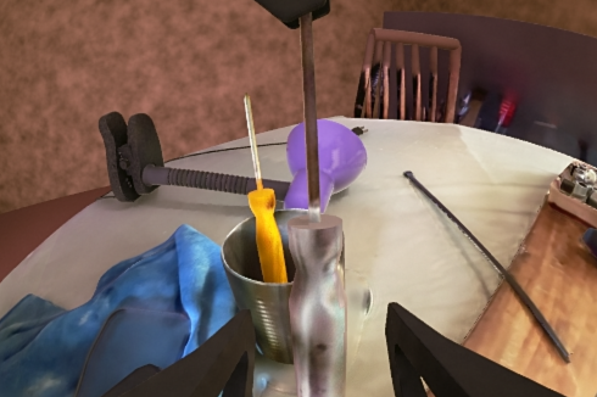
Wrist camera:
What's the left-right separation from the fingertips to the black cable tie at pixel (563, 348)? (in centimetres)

18.7 centimetres right or so.

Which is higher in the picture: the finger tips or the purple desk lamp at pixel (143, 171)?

In the picture, the purple desk lamp at pixel (143, 171) appears higher than the finger tips.

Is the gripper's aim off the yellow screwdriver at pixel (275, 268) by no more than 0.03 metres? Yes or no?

no

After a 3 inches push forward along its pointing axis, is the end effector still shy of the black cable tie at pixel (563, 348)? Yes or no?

no

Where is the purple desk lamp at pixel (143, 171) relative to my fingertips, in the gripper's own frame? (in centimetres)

It's 22.0 centimetres left, 2.7 centimetres down and 30.2 centimetres forward in the gripper's frame.

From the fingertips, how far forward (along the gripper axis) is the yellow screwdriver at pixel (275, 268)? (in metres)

Roughly 0.113 metres.

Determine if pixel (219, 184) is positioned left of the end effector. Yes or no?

yes

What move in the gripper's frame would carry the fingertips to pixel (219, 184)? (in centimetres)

The fingertips will meet pixel (219, 184) after a gripper-frame move of 10.8 centimetres left, 4.3 centimetres down and 27.9 centimetres forward.

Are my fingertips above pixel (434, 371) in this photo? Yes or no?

Yes.

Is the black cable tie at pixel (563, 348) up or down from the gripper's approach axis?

To aim directly at the black cable tie at pixel (563, 348), the end effector must shift, in its own frame, down.

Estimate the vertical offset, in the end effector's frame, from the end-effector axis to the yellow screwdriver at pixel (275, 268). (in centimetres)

For the arm to point straight at the yellow screwdriver at pixel (275, 268), its up/down shift in gripper coordinates is 5.2 centimetres down.

